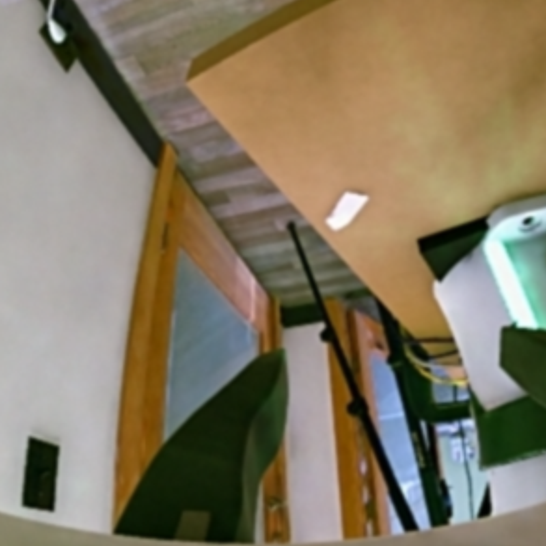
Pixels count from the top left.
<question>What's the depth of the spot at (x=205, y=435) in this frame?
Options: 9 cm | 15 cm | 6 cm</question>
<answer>9 cm</answer>
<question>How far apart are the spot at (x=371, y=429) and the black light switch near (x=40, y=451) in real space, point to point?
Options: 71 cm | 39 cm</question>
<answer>71 cm</answer>
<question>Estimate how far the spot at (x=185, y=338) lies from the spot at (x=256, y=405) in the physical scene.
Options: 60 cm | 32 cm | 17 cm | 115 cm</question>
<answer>115 cm</answer>
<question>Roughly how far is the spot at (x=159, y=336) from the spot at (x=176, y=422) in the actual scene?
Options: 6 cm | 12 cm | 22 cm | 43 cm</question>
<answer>22 cm</answer>
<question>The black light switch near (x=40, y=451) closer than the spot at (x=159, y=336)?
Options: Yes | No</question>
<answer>Yes</answer>
